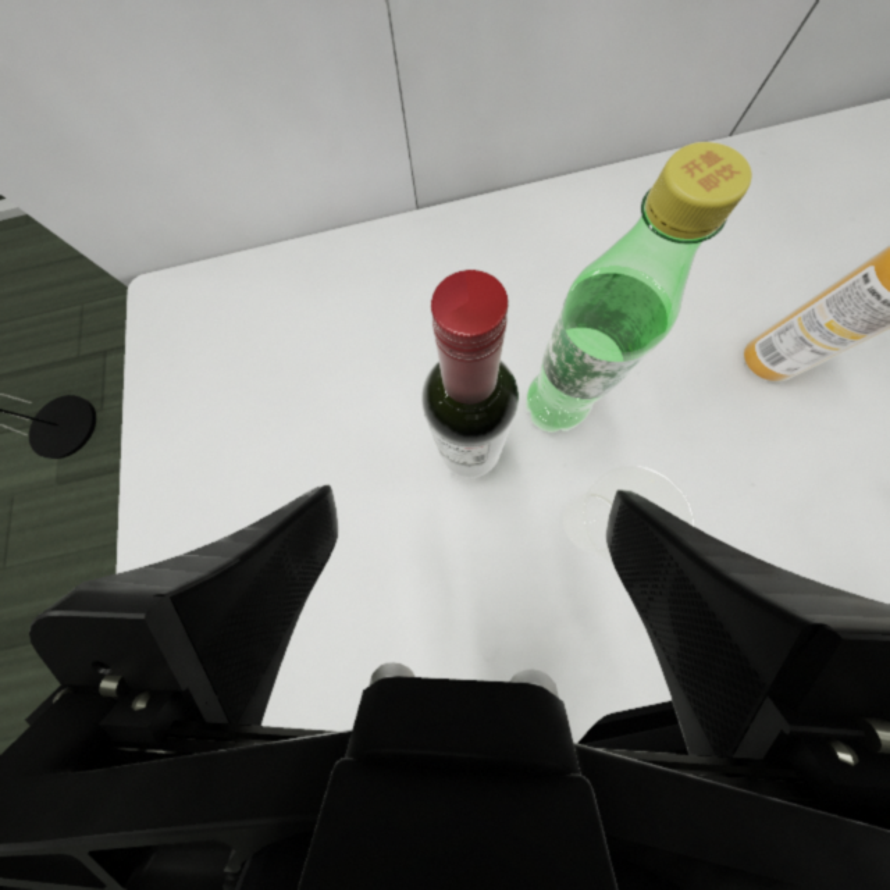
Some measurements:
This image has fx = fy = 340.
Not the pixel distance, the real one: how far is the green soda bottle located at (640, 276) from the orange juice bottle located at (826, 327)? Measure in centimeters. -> Just about 25.1 centimeters.
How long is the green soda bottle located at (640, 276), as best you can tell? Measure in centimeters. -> It comes to about 21.7 centimeters.
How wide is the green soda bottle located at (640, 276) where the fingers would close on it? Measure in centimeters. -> About 5.3 centimeters, judging by the image.
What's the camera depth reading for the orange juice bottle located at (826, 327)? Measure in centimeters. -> 27.7 centimeters.
